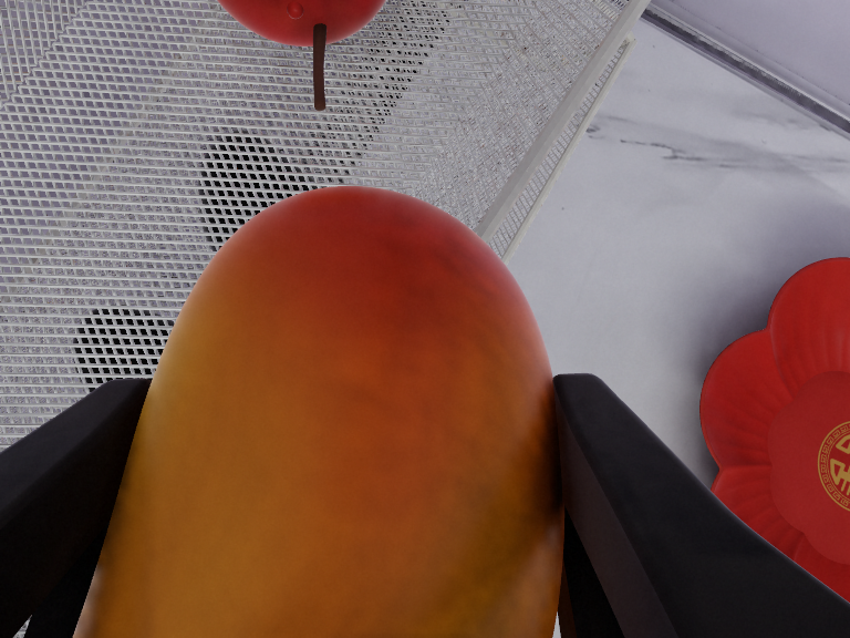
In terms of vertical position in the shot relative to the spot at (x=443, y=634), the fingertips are further up.
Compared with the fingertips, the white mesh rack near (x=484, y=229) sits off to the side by 2 cm to the right.
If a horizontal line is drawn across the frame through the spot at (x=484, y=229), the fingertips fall below it.
